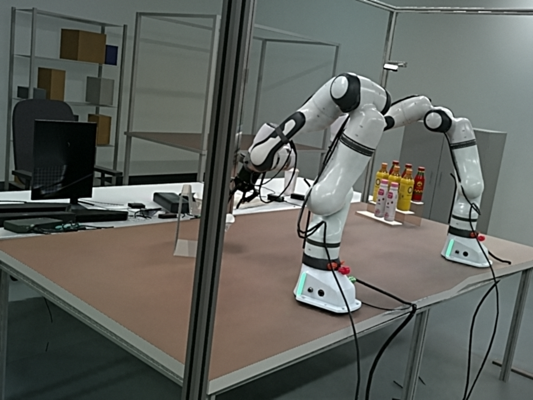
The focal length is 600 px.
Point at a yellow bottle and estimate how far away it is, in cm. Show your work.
Position in the image: (407, 184)
Edges: (401, 211), (408, 173)
Size in the image = √((408 − 401)² + (211 − 173)²) = 39 px
Actual size ≈ 20.8 cm
Depth = focal length × actual size / size in the image = 600 × 20.8 / 39 = 320.0 cm
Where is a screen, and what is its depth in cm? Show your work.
Position in the image: (73, 146)
Edges: (32, 164), (94, 167)
Size in the image = √((94 − 32)² + (167 − 164)²) = 62 px
Actual size ≈ 27.5 cm
Depth = focal length × actual size / size in the image = 600 × 27.5 / 62 = 266.1 cm
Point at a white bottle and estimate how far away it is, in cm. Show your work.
Position in the image: (389, 206)
Edges: (388, 221), (394, 187)
Size in the image = √((394 − 388)² + (221 − 187)²) = 35 px
Actual size ≈ 19.1 cm
Depth = focal length × actual size / size in the image = 600 × 19.1 / 35 = 327.4 cm
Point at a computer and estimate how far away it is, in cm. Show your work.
Position in the image: (85, 214)
Edges: (75, 216), (128, 213)
Size in the image = √((128 − 75)² + (216 − 213)²) = 53 px
Actual size ≈ 23.8 cm
Depth = focal length × actual size / size in the image = 600 × 23.8 / 53 = 269.4 cm
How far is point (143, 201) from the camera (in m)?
3.094
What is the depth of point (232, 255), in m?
2.354
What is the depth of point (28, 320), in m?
3.208
